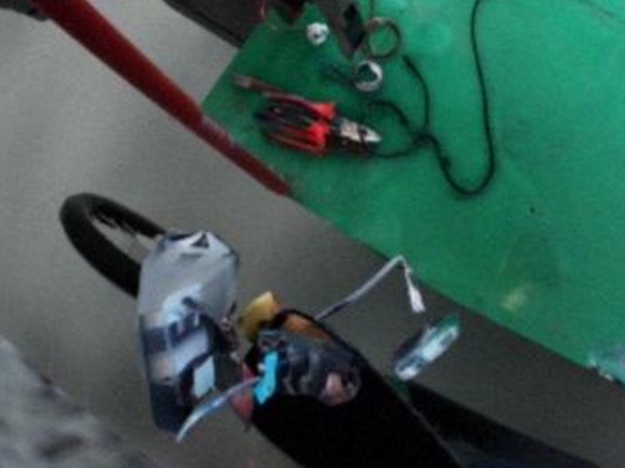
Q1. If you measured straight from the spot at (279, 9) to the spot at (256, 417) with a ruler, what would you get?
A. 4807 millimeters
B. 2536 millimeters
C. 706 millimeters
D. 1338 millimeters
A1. C

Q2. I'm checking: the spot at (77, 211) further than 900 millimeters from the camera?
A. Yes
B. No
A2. A

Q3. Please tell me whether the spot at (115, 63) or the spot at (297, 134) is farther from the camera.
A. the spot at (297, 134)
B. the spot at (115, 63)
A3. A

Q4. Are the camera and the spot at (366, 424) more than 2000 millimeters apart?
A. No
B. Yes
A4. A

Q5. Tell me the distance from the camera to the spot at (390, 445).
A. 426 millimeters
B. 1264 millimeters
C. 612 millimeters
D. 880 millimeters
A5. D

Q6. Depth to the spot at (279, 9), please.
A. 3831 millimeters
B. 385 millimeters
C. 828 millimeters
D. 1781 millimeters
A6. C

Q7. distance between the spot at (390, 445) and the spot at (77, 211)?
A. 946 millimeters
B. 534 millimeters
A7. A

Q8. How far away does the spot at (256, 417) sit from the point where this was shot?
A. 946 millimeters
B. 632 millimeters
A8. A

